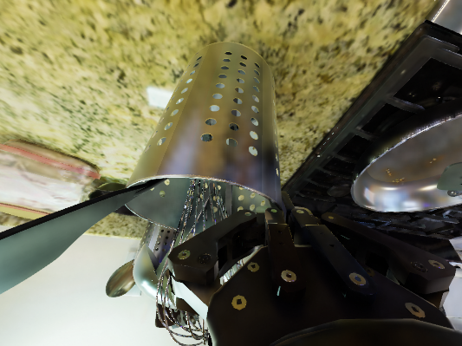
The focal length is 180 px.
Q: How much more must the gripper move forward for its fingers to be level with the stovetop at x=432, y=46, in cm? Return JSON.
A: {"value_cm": 8.3}
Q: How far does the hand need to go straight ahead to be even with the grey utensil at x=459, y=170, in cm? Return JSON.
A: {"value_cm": 14.3}
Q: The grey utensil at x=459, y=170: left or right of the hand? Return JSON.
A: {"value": "right"}
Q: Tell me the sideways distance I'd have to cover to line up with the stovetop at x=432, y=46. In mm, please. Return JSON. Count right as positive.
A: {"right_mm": 179}
